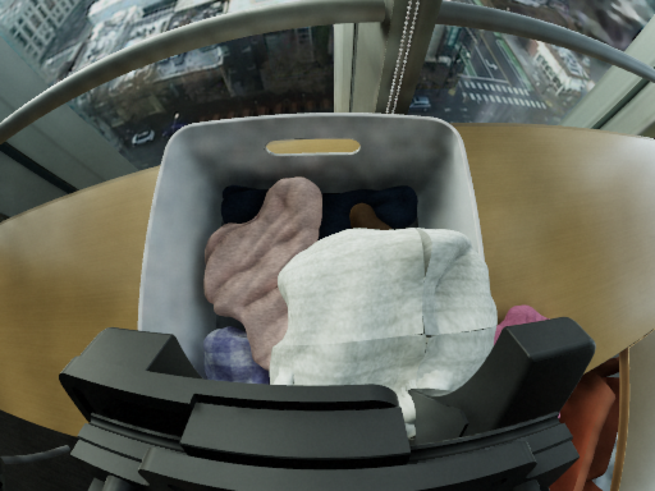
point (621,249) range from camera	38.0 centimeters
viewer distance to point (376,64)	39.2 centimeters
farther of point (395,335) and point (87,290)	Point (87,290)
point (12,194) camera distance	48.2 centimeters
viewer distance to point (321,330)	11.9 centimeters
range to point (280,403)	3.6 centimeters
